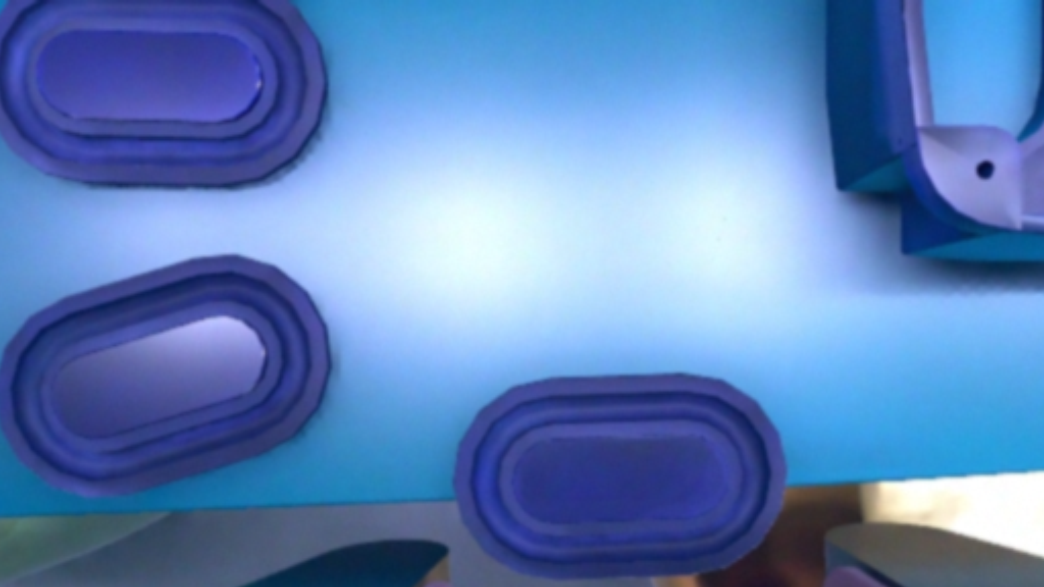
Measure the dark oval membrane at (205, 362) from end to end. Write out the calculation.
Physical size ≈ 5.2 cm
Opposite edges: (0, 425), (326, 326)
Size in pixels = √((326 - 0)² + (425 - 326)²) = 341 px
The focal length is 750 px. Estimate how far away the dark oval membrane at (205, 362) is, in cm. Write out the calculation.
Depth = focal length × physical size / size in pixels = 750 × 5.2 / 341 = 11.4 cm
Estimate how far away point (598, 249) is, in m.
0.12
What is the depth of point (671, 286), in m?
0.12
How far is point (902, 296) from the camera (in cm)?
11.7
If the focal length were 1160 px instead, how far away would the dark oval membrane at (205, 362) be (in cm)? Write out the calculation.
Depth = focal length × physical size / size in pixels = 1160 × 5.2 / 341 = 17.7 cm
